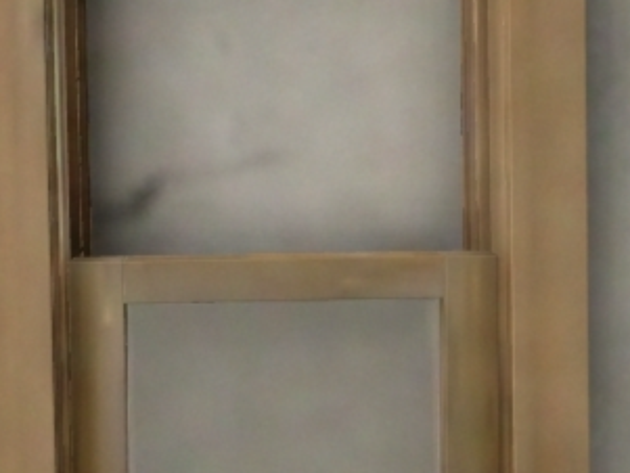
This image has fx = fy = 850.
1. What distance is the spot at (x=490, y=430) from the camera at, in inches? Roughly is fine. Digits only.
4
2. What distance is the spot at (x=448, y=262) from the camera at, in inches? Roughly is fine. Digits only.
4
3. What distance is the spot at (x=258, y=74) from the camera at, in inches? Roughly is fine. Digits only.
4
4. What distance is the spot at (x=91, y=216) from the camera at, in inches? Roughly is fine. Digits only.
4
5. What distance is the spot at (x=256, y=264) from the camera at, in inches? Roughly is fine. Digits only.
4
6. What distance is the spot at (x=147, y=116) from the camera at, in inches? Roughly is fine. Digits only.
4
